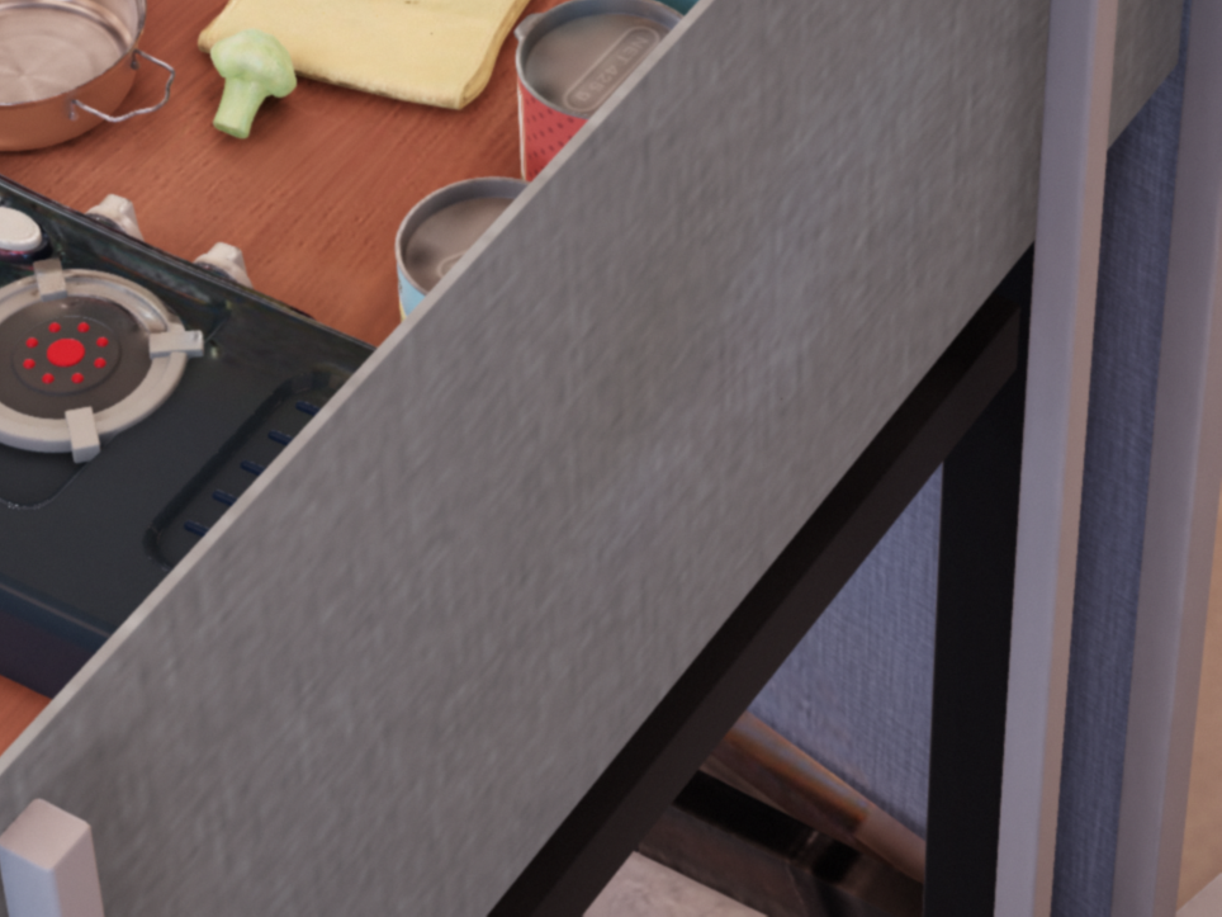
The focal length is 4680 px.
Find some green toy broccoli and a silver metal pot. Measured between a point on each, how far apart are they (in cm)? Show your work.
Green toy broccoli: pixel (245, 66), depth ≈ 171.8 cm
Silver metal pot: pixel (22, 39), depth ≈ 177.3 cm
Gap across the image ≈ 8.7 cm
Depth gap = 177.3 − 171.8 = 5.5 cm
Straight-line distance = √(gap across the image² + depth gap²) = √(8.7² + 5.5²) = 10.3 cm
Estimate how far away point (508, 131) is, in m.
1.727
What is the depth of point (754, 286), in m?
1.588
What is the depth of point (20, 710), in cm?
153.9
